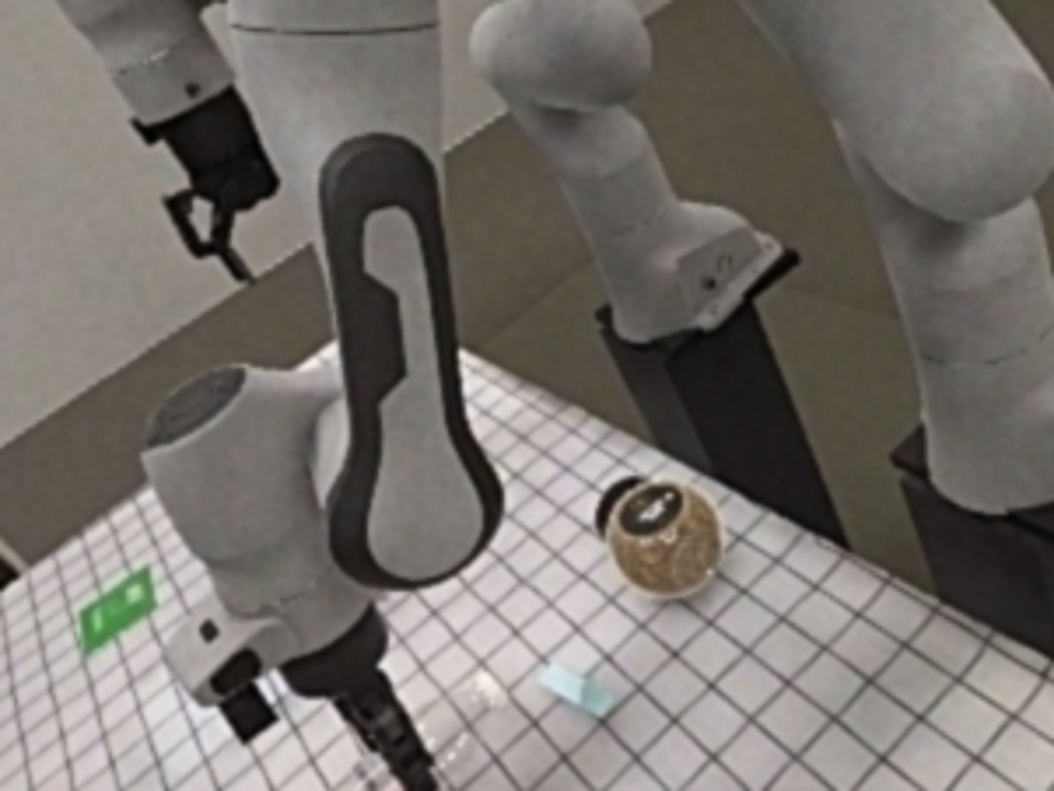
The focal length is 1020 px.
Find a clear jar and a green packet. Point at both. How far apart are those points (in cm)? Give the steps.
Clear jar: at (684, 526), depth ~ 82.9 cm
Green packet: at (124, 603), depth ~ 116.4 cm
Offset across the image ~ 64.9 cm
Depth offset = 116.4 - 82.9 = 33.5 cm
Distance = sqrt(offset across the image**2 + depth offset**2) = sqrt(64.9**2 + 33.5**2) = 73.0 cm
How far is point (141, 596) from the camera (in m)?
1.164
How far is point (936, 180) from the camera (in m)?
0.573
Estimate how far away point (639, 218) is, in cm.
111.0
